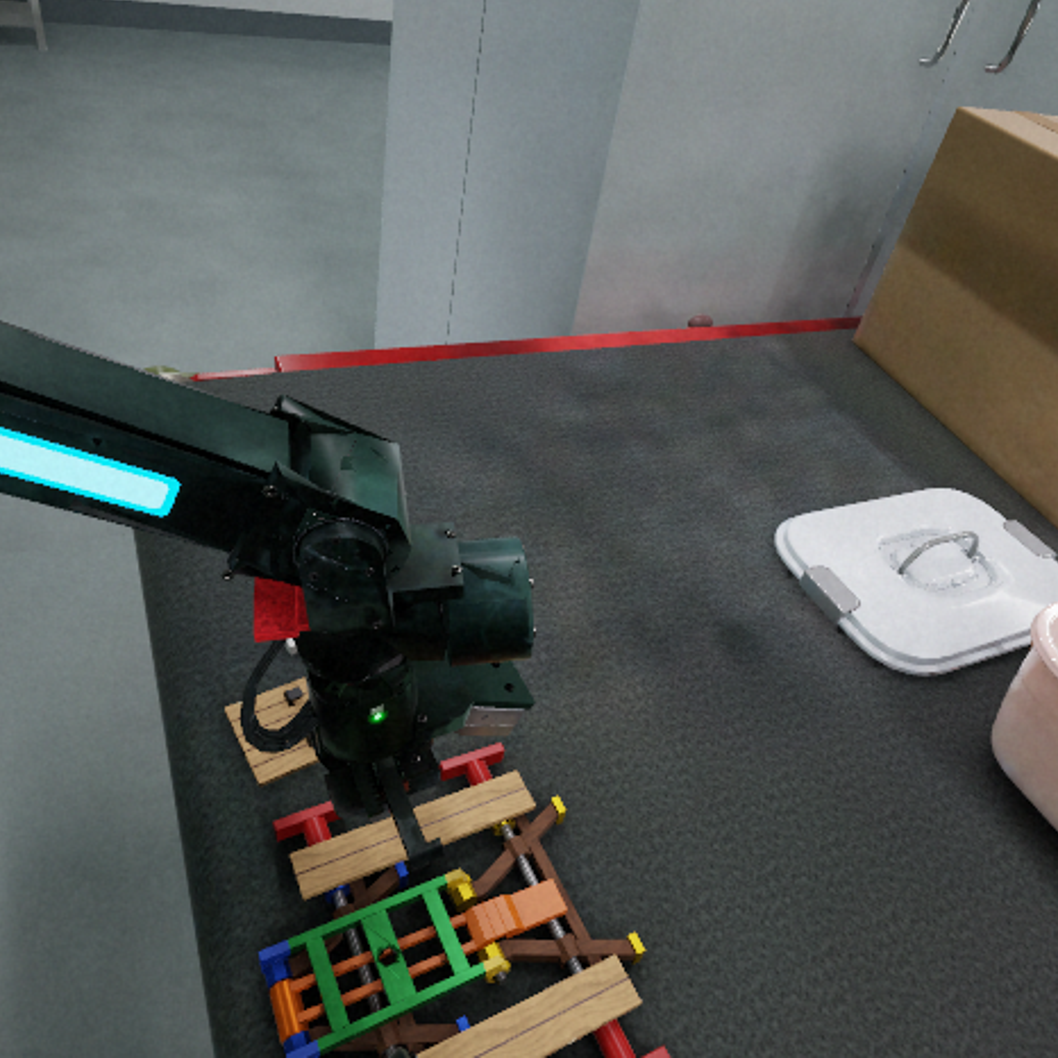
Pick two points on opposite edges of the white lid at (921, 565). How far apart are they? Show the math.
Physical span ~ 21.5 cm
Endpoints: (860, 504), (1007, 651)
Span in pixels = sqrt((1007 - 860)**2 + (651 - 504)**2) = 208 px
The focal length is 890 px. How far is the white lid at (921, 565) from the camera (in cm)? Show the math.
Depth = focal length * physical span / span in pixels = 890 * 21.5 / 208 = 92.0 cm
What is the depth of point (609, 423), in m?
1.062
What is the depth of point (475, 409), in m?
1.034
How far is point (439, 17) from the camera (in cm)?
161.8
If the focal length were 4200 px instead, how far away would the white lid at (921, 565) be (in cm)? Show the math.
Depth = focal length * physical span / span in pixels = 4200 * 21.5 / 208 = 434.1 cm
